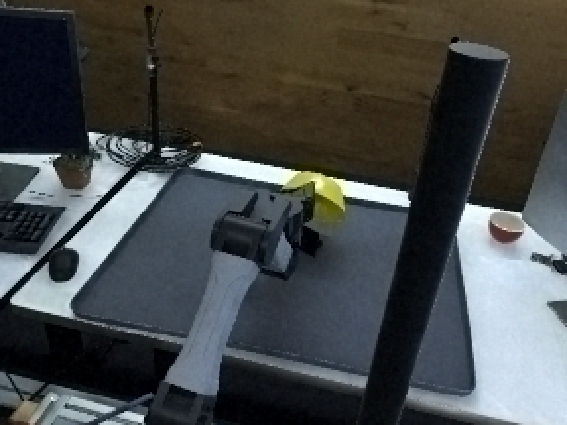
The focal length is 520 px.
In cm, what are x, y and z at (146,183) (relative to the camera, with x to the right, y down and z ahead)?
(-38.8, -8.5, 150.7)

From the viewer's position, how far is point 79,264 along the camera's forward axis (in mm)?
1198

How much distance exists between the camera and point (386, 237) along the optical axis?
137.8 centimetres

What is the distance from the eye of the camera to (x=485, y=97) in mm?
244

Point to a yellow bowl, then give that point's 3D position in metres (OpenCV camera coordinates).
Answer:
(325, 191), at (0.101, -0.051, 1.221)

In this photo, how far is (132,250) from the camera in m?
1.249

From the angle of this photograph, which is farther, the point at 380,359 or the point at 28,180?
the point at 28,180

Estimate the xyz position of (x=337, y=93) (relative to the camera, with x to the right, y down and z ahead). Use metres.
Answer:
(0.314, -0.687, 2.957)

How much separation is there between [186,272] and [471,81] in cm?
102.6

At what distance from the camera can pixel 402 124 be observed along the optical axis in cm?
297.1

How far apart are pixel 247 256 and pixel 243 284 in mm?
41

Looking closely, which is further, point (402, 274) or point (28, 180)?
point (28, 180)

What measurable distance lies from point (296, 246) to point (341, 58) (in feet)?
6.580

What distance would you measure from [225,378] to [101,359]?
0.438 metres

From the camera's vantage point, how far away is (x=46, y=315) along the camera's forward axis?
1079 mm

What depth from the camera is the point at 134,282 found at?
1.160 metres

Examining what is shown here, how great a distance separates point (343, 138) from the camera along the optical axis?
3.097 m
